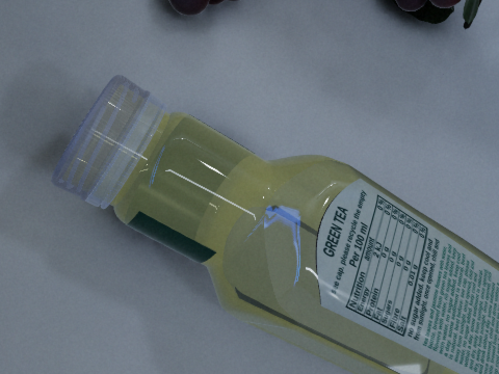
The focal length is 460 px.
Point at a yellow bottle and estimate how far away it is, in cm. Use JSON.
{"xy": [265, 231], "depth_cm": 13.6}
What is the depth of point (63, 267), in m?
0.156
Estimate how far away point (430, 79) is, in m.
0.266
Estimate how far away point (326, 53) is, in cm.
23.5
